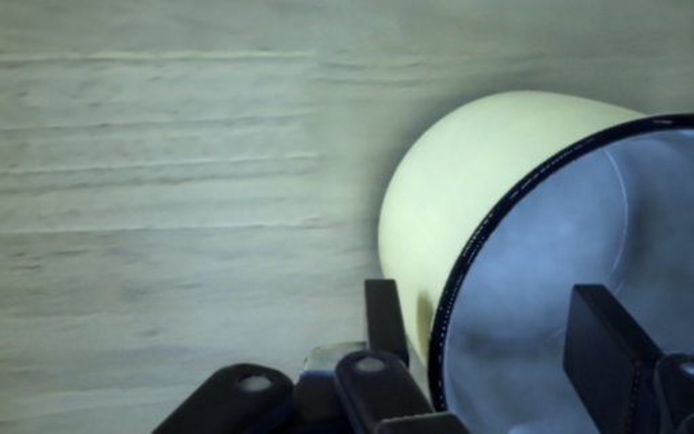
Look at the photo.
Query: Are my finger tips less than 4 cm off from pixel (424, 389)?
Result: No
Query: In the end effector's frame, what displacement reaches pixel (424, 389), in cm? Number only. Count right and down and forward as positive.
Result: -0.4, 5.6, 6.5
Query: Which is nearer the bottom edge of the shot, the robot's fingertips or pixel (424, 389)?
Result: Pixel (424, 389)
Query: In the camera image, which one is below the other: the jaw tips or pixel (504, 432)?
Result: Pixel (504, 432)
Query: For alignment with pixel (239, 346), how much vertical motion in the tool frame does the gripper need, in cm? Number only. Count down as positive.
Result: 3.6
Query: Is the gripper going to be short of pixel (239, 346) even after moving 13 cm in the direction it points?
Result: No
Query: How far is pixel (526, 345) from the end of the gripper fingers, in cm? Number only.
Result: 7.2
